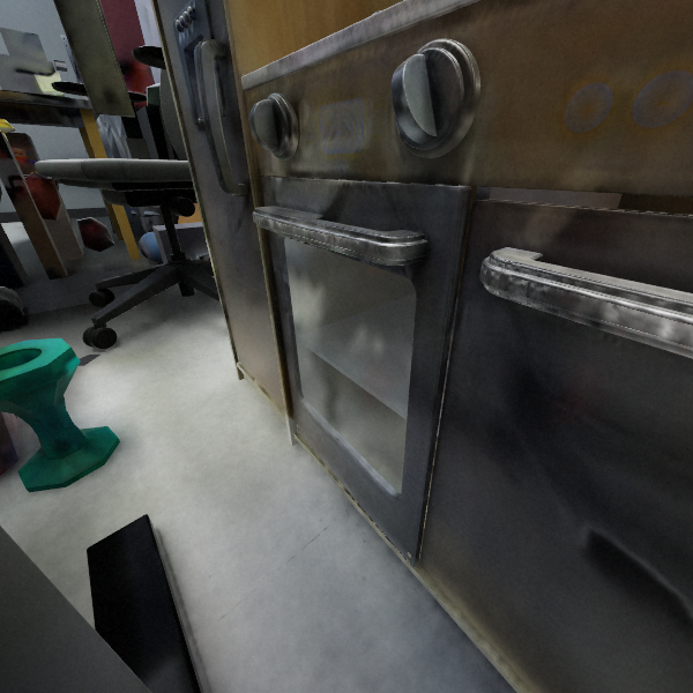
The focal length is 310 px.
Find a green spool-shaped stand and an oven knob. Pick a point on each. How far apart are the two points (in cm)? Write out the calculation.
Green spool-shaped stand: at (25, 365), depth ≈ 44.8 cm
Oven knob: at (433, 79), depth ≈ 17.0 cm
Difference in the image plane ≈ 57.7 cm
Depth difference = 44.8 - 17.0 = 27.8 cm
Distance = √(difference in the image plane² + depth difference²) = √(57.7² + 27.8²) = 64.0 cm
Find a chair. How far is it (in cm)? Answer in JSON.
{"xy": [132, 176], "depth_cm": 74.0}
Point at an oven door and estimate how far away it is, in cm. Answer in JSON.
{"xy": [355, 265], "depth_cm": 30.5}
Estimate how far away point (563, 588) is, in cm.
22.9
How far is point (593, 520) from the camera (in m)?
0.20
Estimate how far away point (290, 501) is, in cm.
49.1
